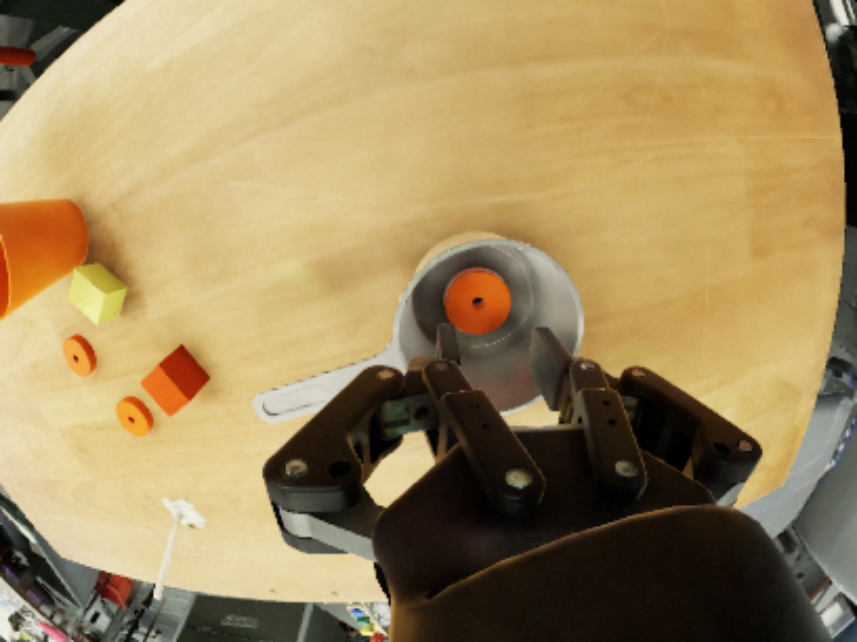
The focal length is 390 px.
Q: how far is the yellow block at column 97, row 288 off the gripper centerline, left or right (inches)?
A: 9.6 in to the left
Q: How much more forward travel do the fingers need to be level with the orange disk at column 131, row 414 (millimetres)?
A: About 48 mm
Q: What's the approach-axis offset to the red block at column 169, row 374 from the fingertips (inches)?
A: About 1.0 in
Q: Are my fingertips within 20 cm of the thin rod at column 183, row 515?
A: Nope
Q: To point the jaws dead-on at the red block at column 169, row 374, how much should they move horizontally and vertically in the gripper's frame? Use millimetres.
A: 192 mm to the left, then 40 mm down
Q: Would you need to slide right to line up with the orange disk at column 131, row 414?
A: Nope
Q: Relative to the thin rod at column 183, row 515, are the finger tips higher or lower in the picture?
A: Higher
